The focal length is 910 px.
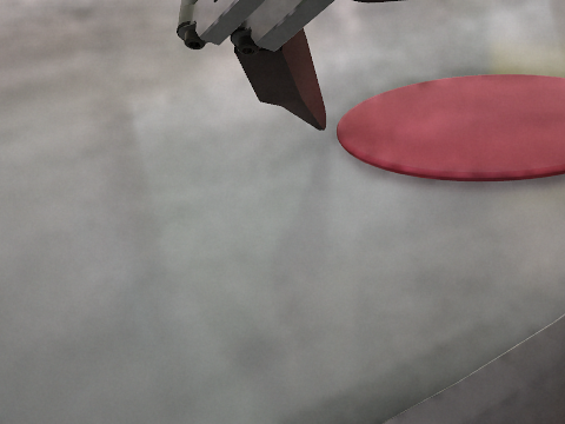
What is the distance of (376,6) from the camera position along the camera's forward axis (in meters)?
0.456

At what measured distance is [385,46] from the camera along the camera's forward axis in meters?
0.381

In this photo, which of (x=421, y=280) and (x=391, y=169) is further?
(x=391, y=169)

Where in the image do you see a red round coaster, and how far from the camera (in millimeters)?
(511,114), 278 millimeters

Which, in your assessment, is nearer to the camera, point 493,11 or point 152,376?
point 152,376

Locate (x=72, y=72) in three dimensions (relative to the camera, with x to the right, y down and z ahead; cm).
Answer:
(-9.2, -6.1, 39.7)

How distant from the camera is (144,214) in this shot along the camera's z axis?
244 millimetres

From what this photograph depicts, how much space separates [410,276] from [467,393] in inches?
1.92

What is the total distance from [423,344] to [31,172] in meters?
0.158

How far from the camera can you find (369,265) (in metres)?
0.204

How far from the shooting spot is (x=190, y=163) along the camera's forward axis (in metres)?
0.277

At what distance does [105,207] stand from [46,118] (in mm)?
99

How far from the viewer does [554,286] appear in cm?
18.8

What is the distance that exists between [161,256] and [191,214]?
0.078 feet

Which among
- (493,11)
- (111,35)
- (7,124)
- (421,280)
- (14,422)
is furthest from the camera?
(111,35)

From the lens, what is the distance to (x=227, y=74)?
1.202 feet

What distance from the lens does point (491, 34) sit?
1.249 feet

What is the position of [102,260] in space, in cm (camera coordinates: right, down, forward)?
(-4.4, 1.2, 22.1)
